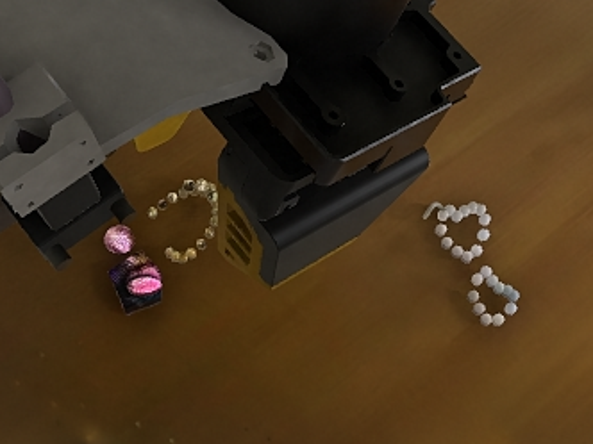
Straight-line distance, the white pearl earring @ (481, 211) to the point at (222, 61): 17.1 cm.
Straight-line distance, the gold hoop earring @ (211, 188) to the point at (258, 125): 11.3 cm.
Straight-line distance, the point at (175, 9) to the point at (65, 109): 4.9 cm.
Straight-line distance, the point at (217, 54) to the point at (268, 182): 3.4 cm.
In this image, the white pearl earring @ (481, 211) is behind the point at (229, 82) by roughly 15.0 cm.
